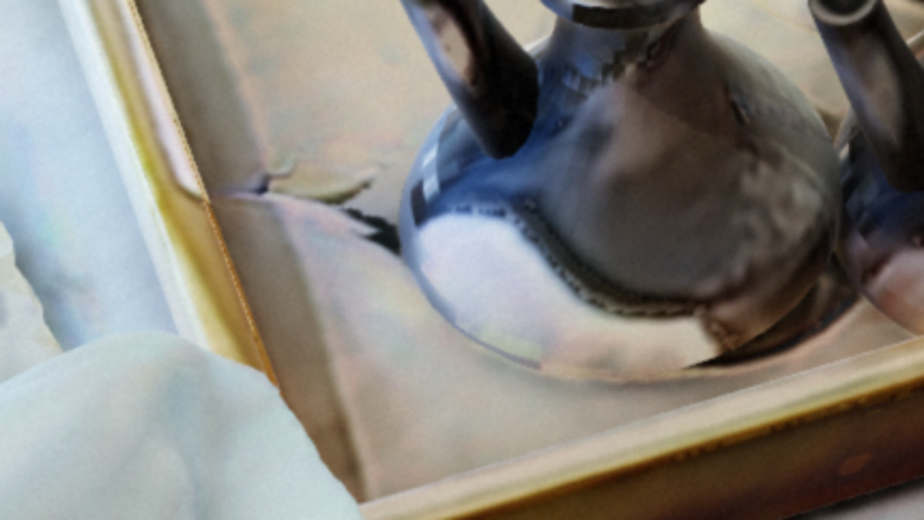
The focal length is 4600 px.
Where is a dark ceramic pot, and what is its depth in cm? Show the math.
Location: (628, 207)
Edge pixels: (397, 213), (775, 64)
Span in pixels = √((775 − 397)² + (213 − 64)²) = 406 px
True span ≈ 8.0 cm
Distance = focal length × true span / span in pixels = 4600 × 8.0 / 406 = 90.6 cm
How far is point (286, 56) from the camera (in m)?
0.933
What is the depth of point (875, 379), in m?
0.861
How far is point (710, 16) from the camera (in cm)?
94.2
